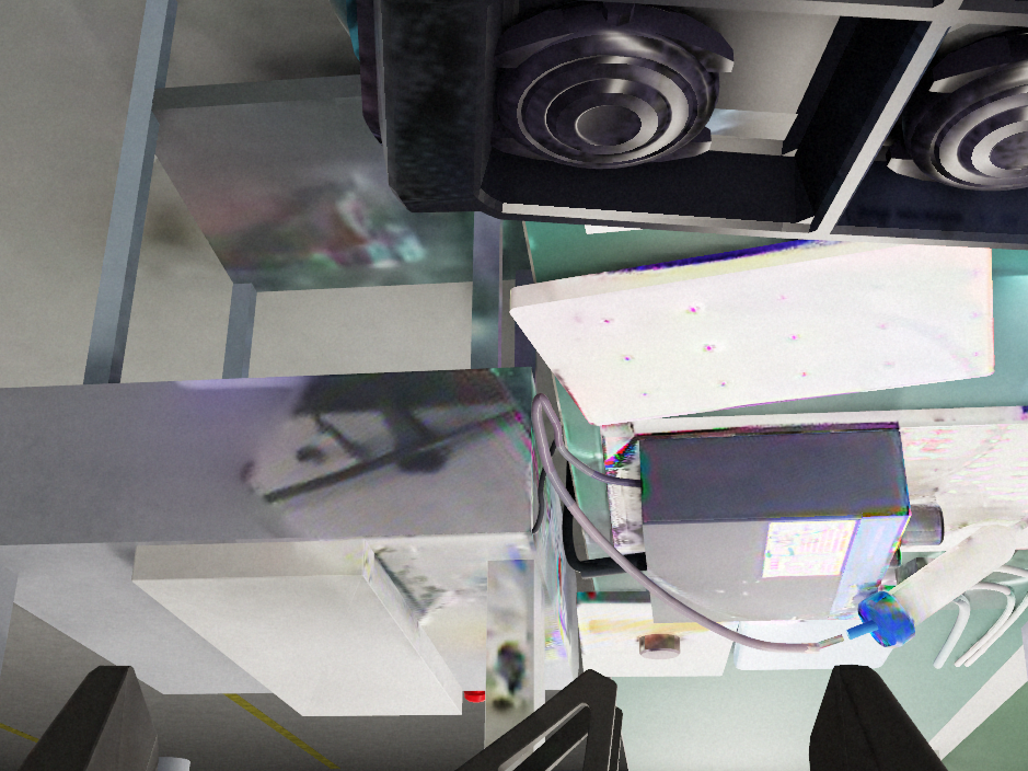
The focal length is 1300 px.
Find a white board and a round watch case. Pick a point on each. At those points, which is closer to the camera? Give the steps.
White board: at (817, 335), depth ≈ 68.7 cm
Round watch case: at (639, 60), depth ≈ 21.8 cm
Comparison: 21.8 < 68.7
Closer: round watch case
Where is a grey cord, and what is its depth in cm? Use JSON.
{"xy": [737, 637], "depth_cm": 89.9}
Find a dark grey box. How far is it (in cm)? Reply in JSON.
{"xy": [788, 495], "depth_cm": 79.0}
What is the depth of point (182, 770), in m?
1.166
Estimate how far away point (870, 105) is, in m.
0.220
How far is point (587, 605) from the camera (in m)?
1.165
